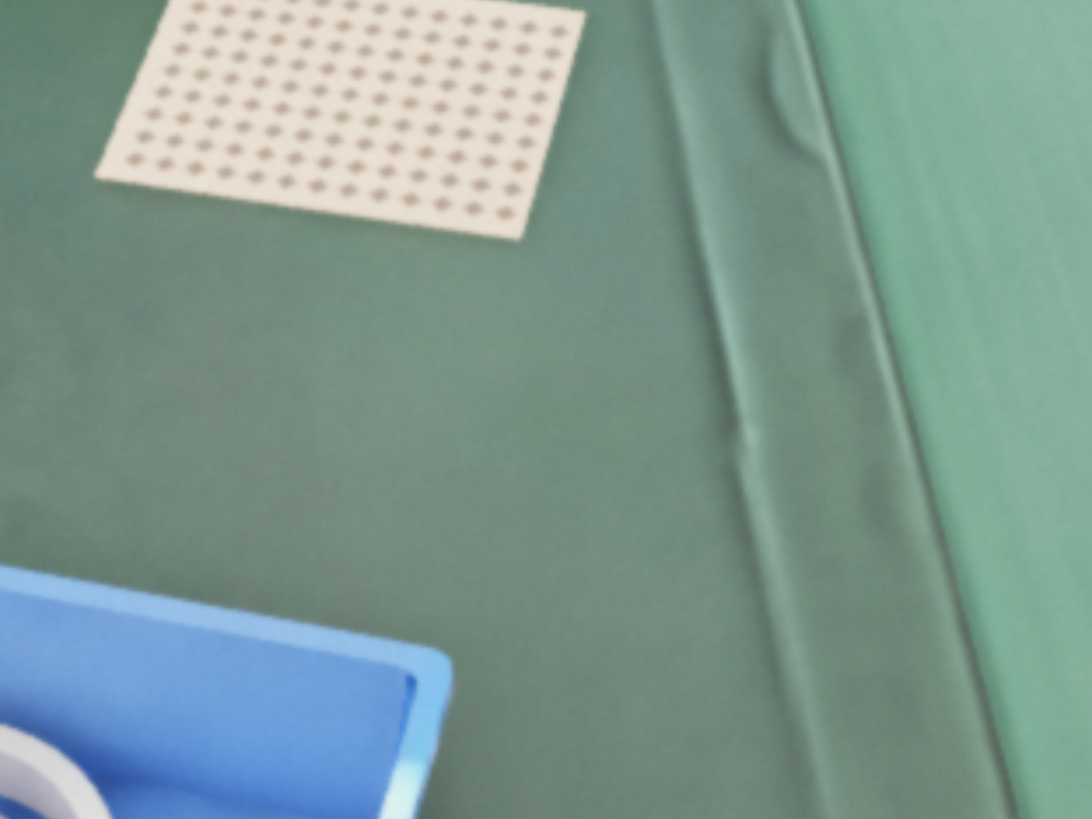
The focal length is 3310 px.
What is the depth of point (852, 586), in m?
0.794
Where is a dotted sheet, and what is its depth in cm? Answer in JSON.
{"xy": [421, 64], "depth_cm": 94.5}
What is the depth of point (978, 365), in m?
0.852
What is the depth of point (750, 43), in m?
0.943
